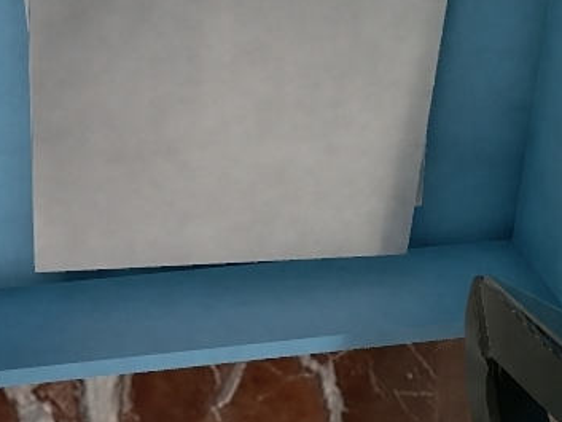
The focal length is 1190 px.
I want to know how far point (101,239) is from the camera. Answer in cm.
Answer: 22.9 centimeters.
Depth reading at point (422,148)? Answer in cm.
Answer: 23.5 centimeters.
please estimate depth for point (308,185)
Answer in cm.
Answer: 23.3 centimeters.
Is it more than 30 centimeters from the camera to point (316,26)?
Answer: No.
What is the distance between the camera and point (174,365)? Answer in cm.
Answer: 22.5 centimeters.
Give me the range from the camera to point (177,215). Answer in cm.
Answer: 23.0 centimeters.
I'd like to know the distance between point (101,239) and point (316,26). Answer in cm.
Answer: 5.8 centimeters.
